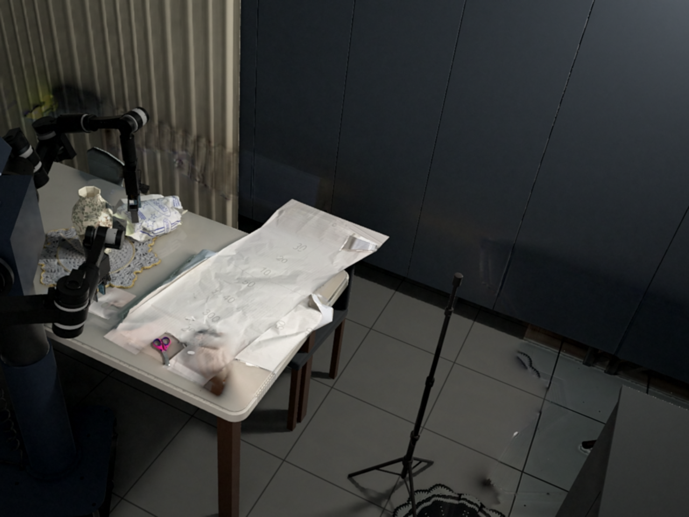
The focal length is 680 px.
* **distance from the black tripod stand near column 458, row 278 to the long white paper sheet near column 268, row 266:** 0.8 m
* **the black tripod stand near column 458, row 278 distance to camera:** 2.1 m
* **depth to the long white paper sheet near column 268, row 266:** 2.6 m
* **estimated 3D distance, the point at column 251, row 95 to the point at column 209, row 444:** 1.8 m
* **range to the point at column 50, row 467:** 2.4 m
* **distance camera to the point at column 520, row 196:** 3.2 m
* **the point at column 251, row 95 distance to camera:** 3.6 m
